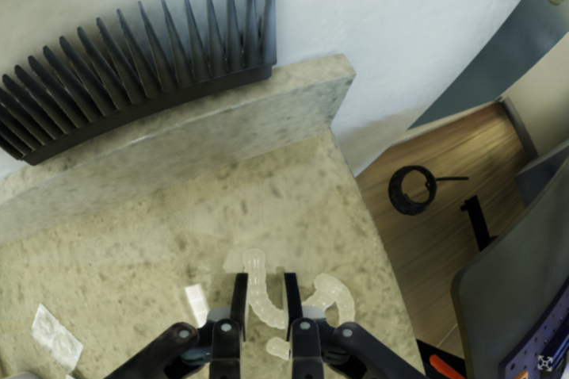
the spot at [497, 261] from fingertips, gripper axes = right by 24.2 centimetres / down by 3.4 centimetres / forward by 2.3 centimetres
the spot at [99, 212] from fingertips, gripper axes = left by 13.9 centimetres / up by 2.2 centimetres / forward by 4.5 centimetres
the spot at [345, 86] from fingertips, gripper axes = right by 4.9 centimetres / up by 11.6 centimetres / forward by 3.5 centimetres
